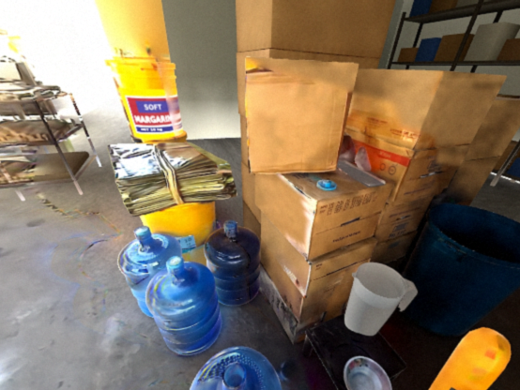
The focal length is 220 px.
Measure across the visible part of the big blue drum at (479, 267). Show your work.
True size ≈ 62.6 cm
Edge pixels: (452, 336), (501, 215)
Size in the image = √((501 − 452)² + (336 − 215)²) = 131 px
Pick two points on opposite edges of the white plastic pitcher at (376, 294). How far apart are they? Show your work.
True size ≈ 29.8 cm
Edge pixels: (352, 330), (394, 270)
Size in the image = √((394 − 352)² + (330 − 270)²) = 73 px
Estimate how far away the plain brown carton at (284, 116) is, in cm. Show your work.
True size ≈ 30.1 cm
Edge pixels: (245, 114), (347, 120)
Size in the image = √((347 − 245)² + (120 − 114)²) = 102 px
Distance = focal length × true size ÷ size in the image = 220 × 30.1 ÷ 102 = 64.9 cm
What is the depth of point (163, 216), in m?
1.06
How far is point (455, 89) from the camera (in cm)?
60.4
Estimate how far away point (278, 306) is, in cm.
110.7
